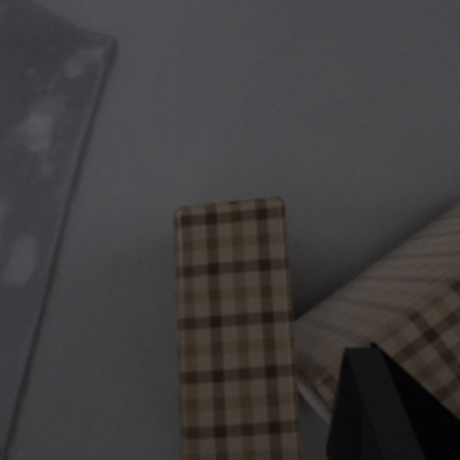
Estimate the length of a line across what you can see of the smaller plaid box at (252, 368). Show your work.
Actual span ≈ 3.0 cm
Endpoints: (177, 371), (295, 367)
Apparent span = √((295 - 177)² + (371 - 367)²) = 118 px
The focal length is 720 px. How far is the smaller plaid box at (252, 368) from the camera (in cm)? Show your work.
Depth = focal length · actual span / apparent span = 720 · 3.0 / 118 = 18.3 cm
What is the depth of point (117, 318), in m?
0.289
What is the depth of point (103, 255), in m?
0.293
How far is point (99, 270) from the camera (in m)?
0.292
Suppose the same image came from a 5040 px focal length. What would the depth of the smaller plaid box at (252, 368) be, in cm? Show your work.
Depth = focal length · actual span / apparent span = 5040 · 3.0 / 118 = 128.1 cm
